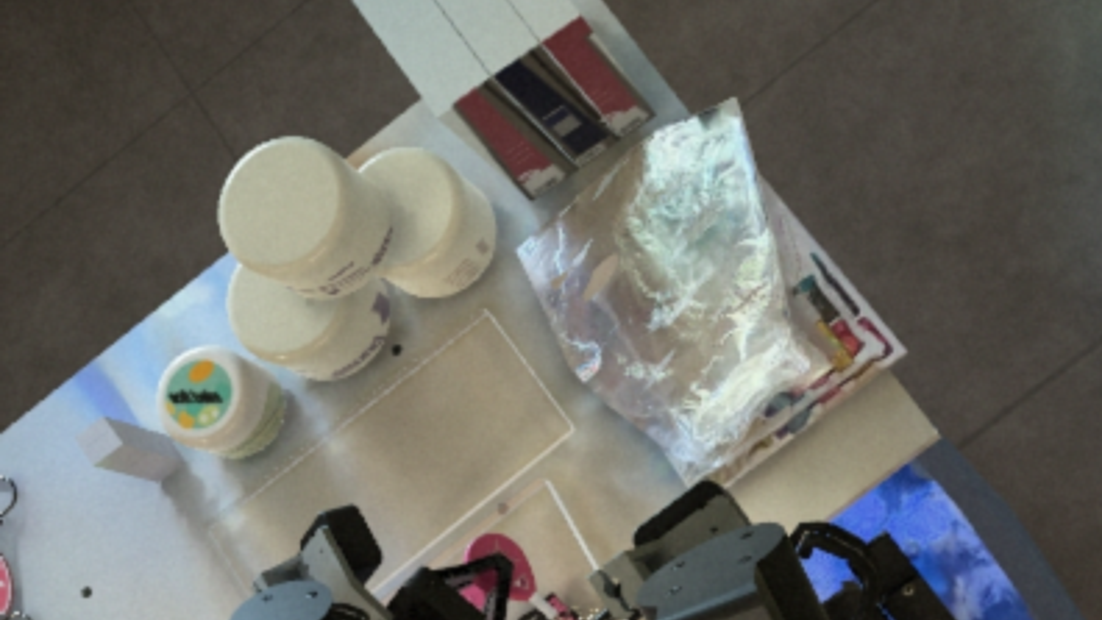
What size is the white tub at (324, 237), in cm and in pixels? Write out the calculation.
Actual span ≈ 10.9 cm
Opposite edges: (228, 178), (386, 257)
Span in pixels = √((386 - 228)² + (257 - 178)²) = 177 px
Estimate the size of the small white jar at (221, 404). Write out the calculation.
Actual span ≈ 8.5 cm
Opposite edges: (163, 375), (277, 432)
Span in pixels = √((277 - 163)² + (432 - 375)²) = 127 px
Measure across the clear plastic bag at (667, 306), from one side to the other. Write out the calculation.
Actual span ≈ 15.7 cm
Opposite edges: (565, 353), (779, 256)
Span in pixels = √((779 - 565)² + (353 - 256)²) = 235 px
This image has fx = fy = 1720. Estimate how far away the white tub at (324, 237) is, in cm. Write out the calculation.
Distance from the camera = focal length × actual span / span in pixels = 1720 × 10.9 / 177 = 105.9 cm
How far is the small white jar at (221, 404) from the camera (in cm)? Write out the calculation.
Distance from the camera = focal length × actual span / span in pixels = 1720 × 8.5 / 127 = 115.1 cm
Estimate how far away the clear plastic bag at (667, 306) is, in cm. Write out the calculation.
Distance from the camera = focal length × actual span / span in pixels = 1720 × 15.7 / 235 = 114.9 cm
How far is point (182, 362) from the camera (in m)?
1.155
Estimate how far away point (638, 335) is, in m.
1.133
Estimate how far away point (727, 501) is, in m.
0.671
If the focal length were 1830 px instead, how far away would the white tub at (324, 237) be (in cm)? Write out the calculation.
Distance from the camera = focal length × actual span / span in pixels = 1830 × 10.9 / 177 = 112.7 cm
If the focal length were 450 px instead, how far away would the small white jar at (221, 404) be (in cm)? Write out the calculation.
Distance from the camera = focal length × actual span / span in pixels = 450 × 8.5 / 127 = 30.1 cm
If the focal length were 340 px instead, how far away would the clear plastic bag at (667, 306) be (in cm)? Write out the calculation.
Distance from the camera = focal length × actual span / span in pixels = 340 × 15.7 / 235 = 22.7 cm
